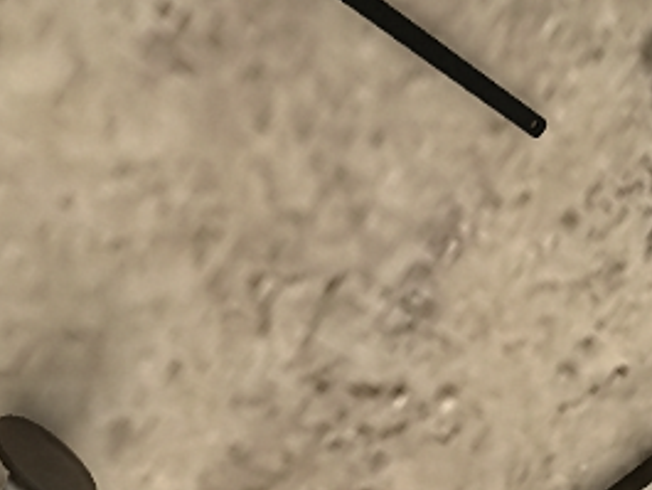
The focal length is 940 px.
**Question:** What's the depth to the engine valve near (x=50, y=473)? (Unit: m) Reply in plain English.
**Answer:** That's 0.238 meters.

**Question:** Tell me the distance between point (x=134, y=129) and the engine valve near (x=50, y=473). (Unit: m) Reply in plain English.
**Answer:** About 0.092 meters.

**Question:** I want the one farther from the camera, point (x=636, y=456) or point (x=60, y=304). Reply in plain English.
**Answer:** My answer is point (x=636, y=456).

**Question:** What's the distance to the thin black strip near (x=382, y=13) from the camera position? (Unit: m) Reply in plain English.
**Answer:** Maybe 0.264 meters.

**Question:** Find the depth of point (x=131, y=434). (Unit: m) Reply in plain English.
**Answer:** It's 0.274 meters away.

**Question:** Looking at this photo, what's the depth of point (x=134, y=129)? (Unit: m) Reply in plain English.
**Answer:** Depth: 0.242 meters.

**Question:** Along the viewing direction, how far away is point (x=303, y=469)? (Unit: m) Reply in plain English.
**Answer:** The camera is 0.312 meters from point (x=303, y=469).

